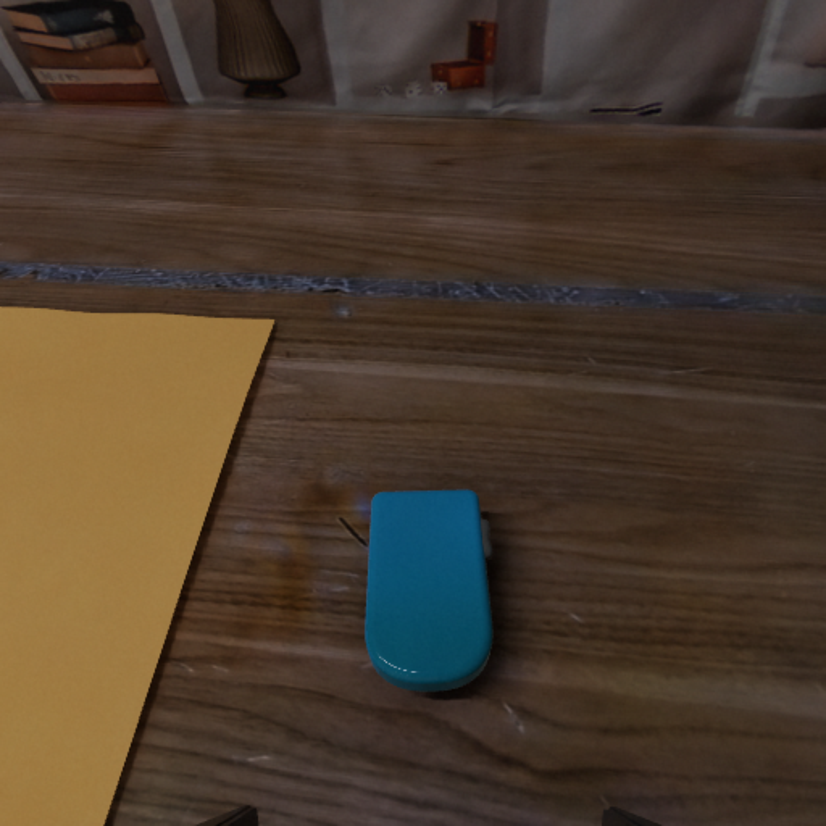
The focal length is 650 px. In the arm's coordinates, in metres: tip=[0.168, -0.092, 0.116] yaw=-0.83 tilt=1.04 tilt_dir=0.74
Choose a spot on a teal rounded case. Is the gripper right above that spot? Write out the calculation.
Teal rounded case: pixel (438, 634)
Going straight down, the gripper lands: below the picture
Gap right in the picture: about 0.004 m
Gap up in the picture: about 0.079 m
Picture right, in the arm's axes = (cos(yaw), sin(yaw)) = (cos(-0.83), sin(-0.83)) = (0.675, -0.738)
Picture up, in the arm's axes = (-sin(yaw), cos(yaw)) = (0.738, 0.675)
Move = gap right * picture right + gap up * picture up = 0.004 * (0.675, -0.738) + 0.079 * (0.738, 0.675) = (0.061, 0.050) m
Goal = tip + move = (0.168, -0.092) + (0.061, 0.050) = (0.229, -0.042) m
Length of the move = sqrt(0.061^2 + 0.050^2) = 0.079 m
Lined up (within 0.02 m)? 0.079 >= 0.02, so no
